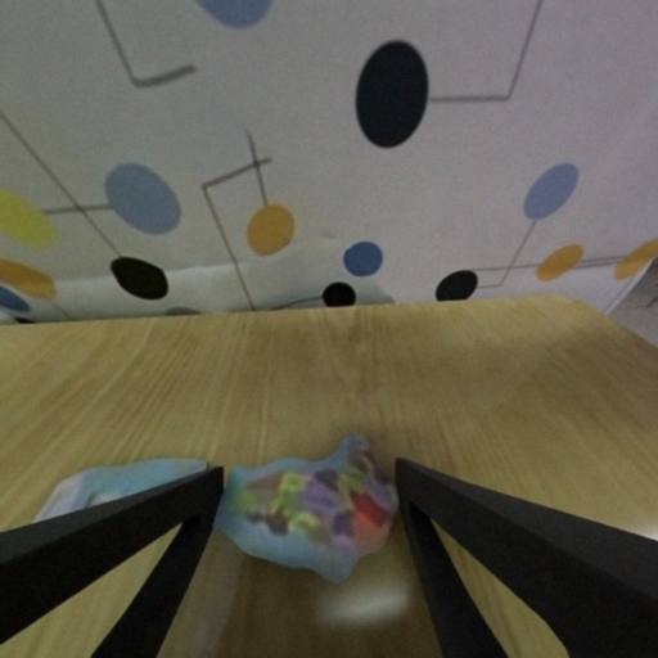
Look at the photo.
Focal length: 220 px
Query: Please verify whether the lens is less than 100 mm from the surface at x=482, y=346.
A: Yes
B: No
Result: B
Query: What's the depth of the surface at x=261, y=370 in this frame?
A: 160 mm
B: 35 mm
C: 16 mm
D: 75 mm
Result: A
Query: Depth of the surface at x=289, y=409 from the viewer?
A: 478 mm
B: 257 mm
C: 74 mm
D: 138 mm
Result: D
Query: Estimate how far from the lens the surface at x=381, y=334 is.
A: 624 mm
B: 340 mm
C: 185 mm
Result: C
